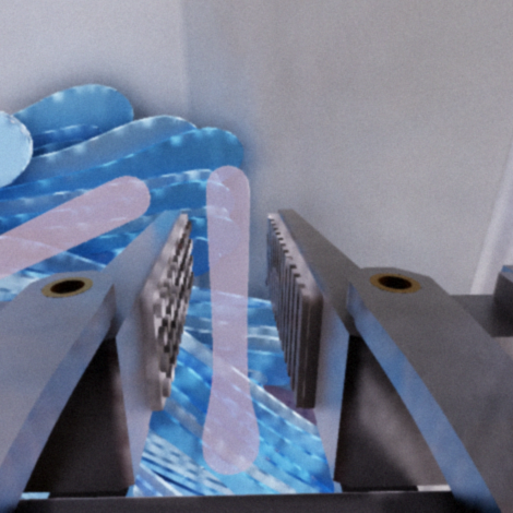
Please check if the fingers are aligned to the pink spatula at pixel (237, 424) within 3.5 centimetres.

No.

Looking through the gripper camera, what's the vertical distance between the gripper's aim line and the spot at pixel (470, 100), in centimeters? A rough figure will do.

Up by 4 centimetres.

Determine the displacement, expressed in the gripper frame, that brings the fingertips to the spot at pixel (312, 68). Use centimeters. A rough figure will do.

Right by 3 centimetres, up by 5 centimetres and forward by 3 centimetres.

How much approach distance remains between the fingertips and the spot at pixel (470, 100), in centimeters? A rough figure will do.

1 centimetre.

